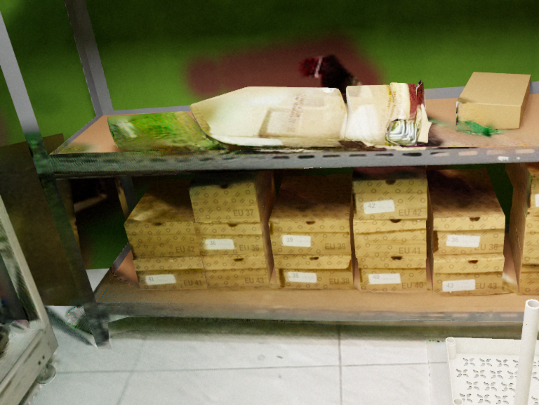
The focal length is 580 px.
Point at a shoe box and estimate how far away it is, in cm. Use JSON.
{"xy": [392, 275], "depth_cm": 133.7}
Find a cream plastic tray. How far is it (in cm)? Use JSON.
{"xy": [511, 353], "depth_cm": 128.2}
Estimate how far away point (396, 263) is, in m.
1.322
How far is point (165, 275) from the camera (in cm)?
146.5
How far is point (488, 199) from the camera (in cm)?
131.3
